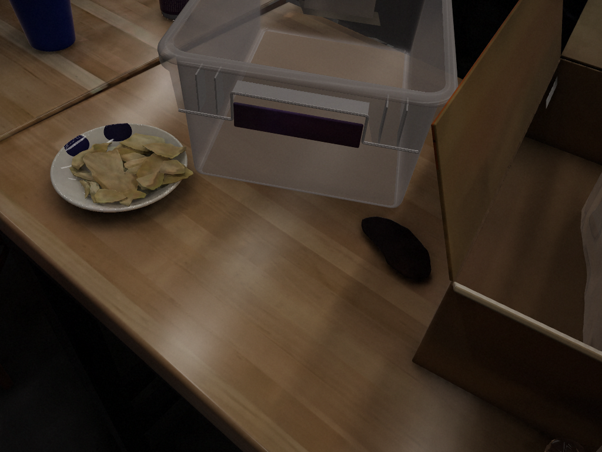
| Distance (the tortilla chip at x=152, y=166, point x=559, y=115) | 48.8 cm |
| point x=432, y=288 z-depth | 50.0 cm |
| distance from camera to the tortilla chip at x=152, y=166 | 54.3 cm |
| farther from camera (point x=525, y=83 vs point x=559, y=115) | Point x=559, y=115 |
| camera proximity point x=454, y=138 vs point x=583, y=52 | Point x=454, y=138 |
